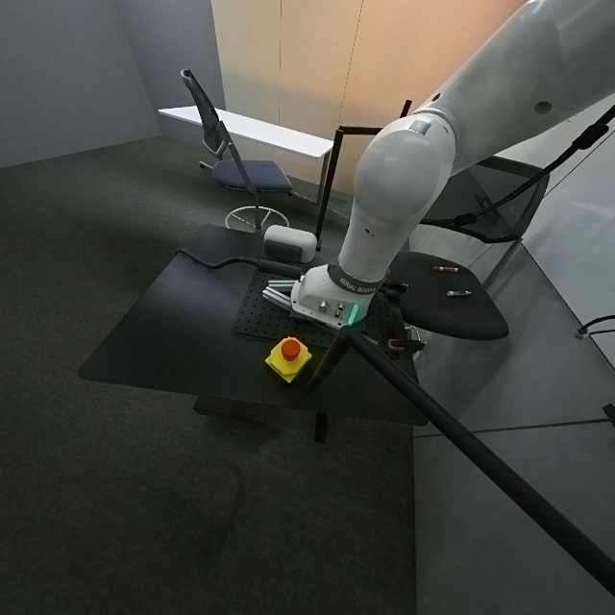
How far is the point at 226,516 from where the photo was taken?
0.84 meters

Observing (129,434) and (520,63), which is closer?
(520,63)

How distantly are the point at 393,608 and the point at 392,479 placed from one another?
1.310 ft

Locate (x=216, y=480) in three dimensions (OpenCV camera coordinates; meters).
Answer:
(-0.440, 0.840, 0.902)

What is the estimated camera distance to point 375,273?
15.22 inches

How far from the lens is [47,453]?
0.88m

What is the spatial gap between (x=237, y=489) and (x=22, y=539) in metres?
0.80

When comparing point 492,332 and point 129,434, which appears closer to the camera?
point 492,332

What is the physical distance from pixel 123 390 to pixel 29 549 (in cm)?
57.3

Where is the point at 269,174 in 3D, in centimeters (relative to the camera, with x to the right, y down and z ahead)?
(-27.5, -96.3, 134.9)

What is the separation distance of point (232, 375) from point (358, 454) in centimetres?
102.9

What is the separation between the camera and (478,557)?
63.0cm

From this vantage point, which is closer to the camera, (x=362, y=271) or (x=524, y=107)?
(x=524, y=107)

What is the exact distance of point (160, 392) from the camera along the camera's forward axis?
108.6 centimetres

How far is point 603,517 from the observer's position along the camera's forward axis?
432mm

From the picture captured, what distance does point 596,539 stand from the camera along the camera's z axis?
0.43 meters

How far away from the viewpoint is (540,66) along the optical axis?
0.523 feet
